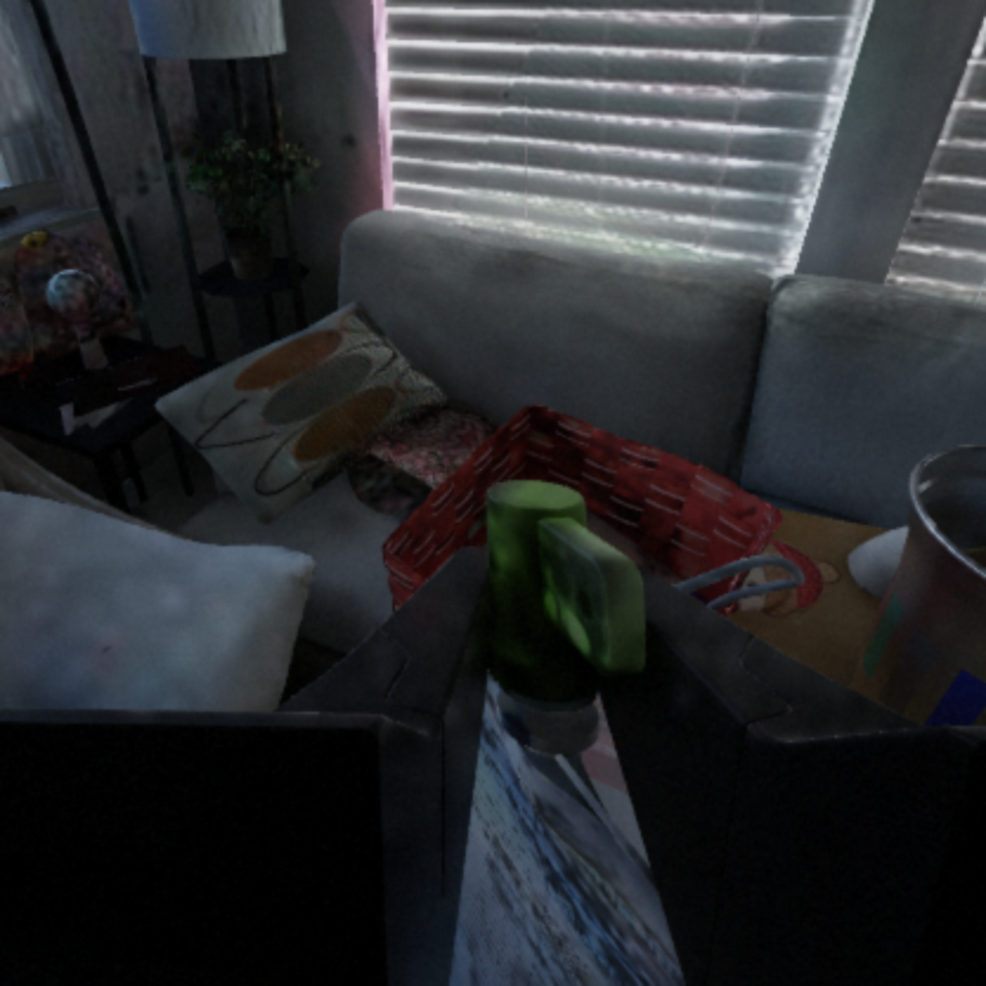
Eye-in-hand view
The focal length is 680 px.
The cushion at (249, 403) measures 10 inches across.
